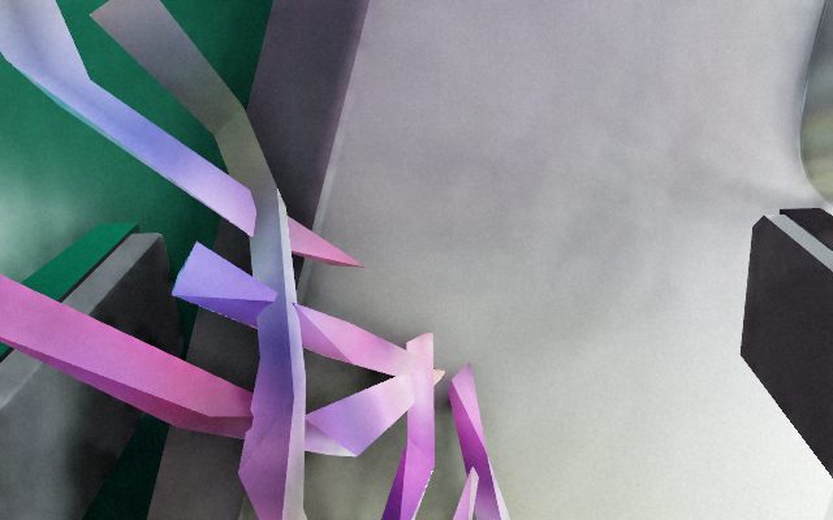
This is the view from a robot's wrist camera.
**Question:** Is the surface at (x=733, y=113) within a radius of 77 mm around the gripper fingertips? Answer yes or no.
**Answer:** Yes

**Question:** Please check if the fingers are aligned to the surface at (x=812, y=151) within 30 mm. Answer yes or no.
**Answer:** No

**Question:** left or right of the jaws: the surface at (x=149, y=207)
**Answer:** The answer is left.

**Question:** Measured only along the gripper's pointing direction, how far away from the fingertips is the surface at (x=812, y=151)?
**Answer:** The surface at (x=812, y=151) is 41 mm ahead.

